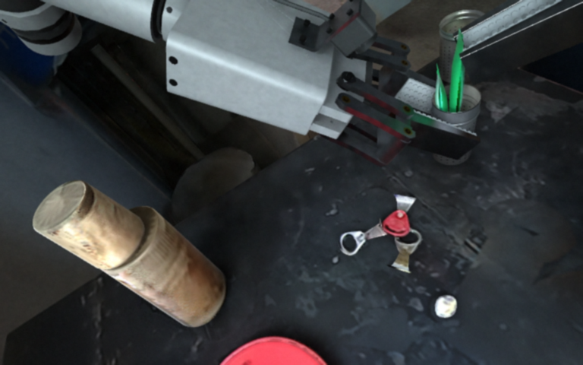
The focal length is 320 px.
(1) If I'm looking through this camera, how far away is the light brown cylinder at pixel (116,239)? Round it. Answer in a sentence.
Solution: The estimated depth of the light brown cylinder at pixel (116,239) from the camera is 0.18 meters.
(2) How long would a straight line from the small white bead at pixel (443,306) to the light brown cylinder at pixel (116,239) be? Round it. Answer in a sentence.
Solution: The light brown cylinder at pixel (116,239) lies at a distance from the small white bead at pixel (443,306) of about 0.20 meters.
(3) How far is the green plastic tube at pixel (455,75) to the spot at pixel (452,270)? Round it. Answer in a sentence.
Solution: distance from the green plastic tube at pixel (455,75) to the spot at pixel (452,270) is roughly 0.13 meters
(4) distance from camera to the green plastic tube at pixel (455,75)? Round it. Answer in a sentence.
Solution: In camera coordinates, the green plastic tube at pixel (455,75) has a depth of 0.21 meters.
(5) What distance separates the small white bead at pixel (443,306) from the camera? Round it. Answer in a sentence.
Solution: From the lens, the small white bead at pixel (443,306) is about 0.20 meters away.
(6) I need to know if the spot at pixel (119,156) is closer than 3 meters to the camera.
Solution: Yes
